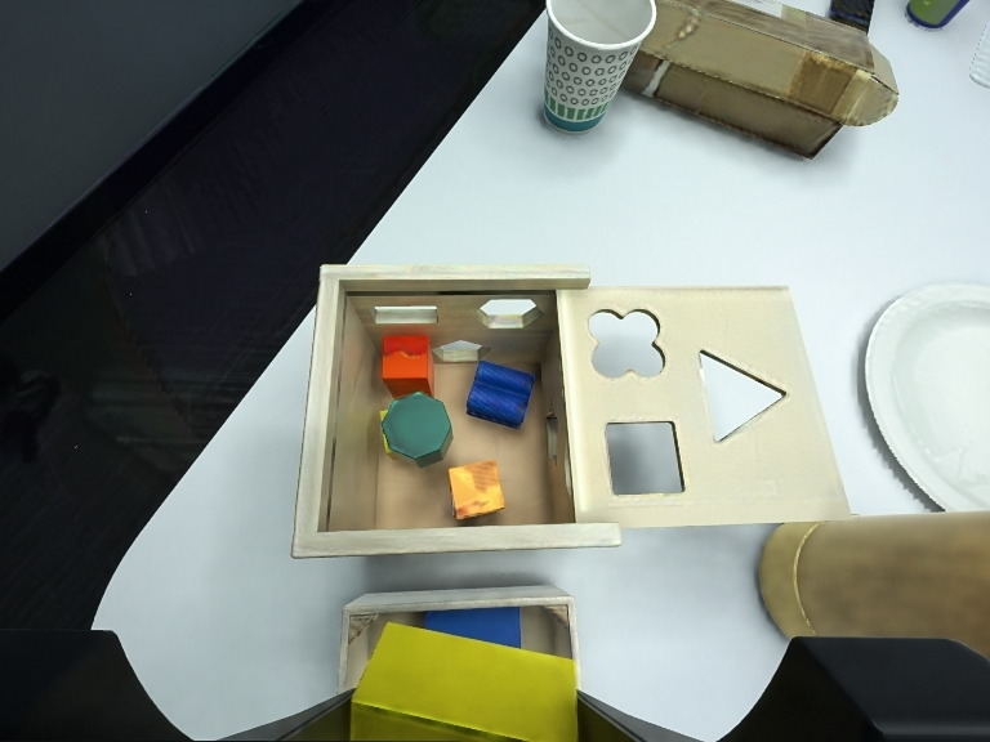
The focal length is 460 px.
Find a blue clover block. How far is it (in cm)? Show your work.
Position in the image: (503, 389)
Edge pixels: (471, 386), (528, 402)
Span in the image = √((528 − 471)² + (402 − 386)²) = 59 px
Real span ≈ 3.9 cm
Distance = focal length × real span / span in the image = 460 × 3.9 / 59 = 30.4 cm
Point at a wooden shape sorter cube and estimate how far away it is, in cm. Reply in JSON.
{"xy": [393, 506], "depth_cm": 31.6}
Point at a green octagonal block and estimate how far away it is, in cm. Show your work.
Position in the image: (419, 412)
Edge pixels: (386, 441), (449, 420)
Span in the image = √((449 − 386)² + (441 − 420)²) = 66 px
Real span ≈ 3.7 cm
Distance = focal length × real span / span in the image = 460 × 3.7 / 66 = 25.8 cm
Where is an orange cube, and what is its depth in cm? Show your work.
Position in the image: (485, 491)
Edge pixels: (471, 464), (481, 515)
Span in the image = √((481 − 471)² + (515 − 464)²) = 52 px
Real span ≈ 2.9 cm
Distance = focal length × real span / span in the image = 460 × 2.9 / 52 = 25.7 cm
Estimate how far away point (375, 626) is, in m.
0.303
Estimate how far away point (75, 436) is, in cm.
105.1
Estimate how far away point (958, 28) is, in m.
0.537
